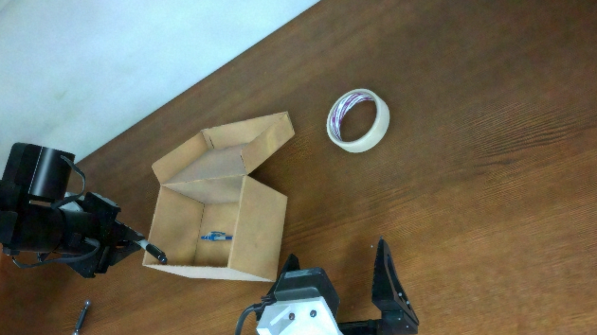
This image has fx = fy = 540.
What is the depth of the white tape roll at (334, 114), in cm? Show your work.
Physical size: about 8.9 cm
Edge pixels: (335, 143), (380, 98)
Apparent size = sqrt((380 - 335)^2 + (143 - 98)^2) = 64 px
Depth = focal length * physical size / apparent size = 540 * 8.9 / 64 = 75.1 cm
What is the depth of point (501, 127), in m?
0.657
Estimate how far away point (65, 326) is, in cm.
111.0
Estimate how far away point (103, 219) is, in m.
0.713
